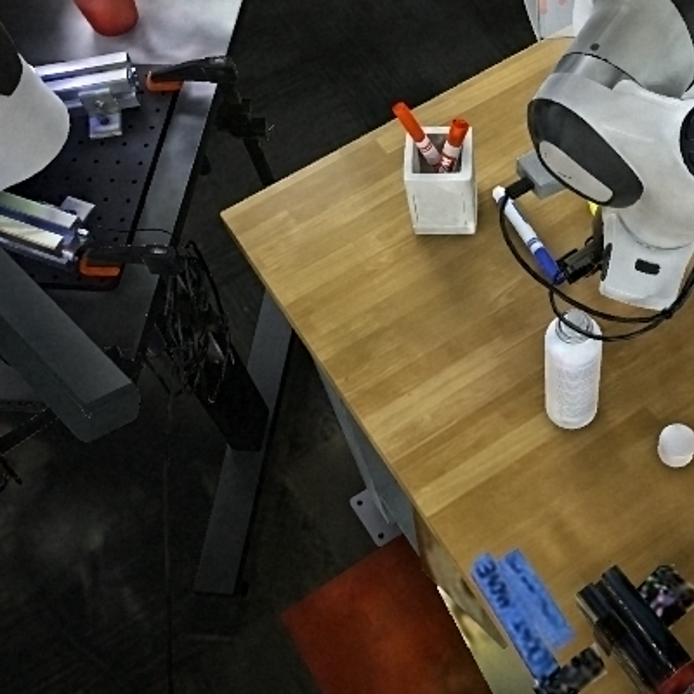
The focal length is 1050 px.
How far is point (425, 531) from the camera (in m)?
1.479
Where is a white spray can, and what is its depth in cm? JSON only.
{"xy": [564, 406], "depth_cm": 97.4}
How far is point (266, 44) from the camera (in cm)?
233.0
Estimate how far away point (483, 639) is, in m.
1.418
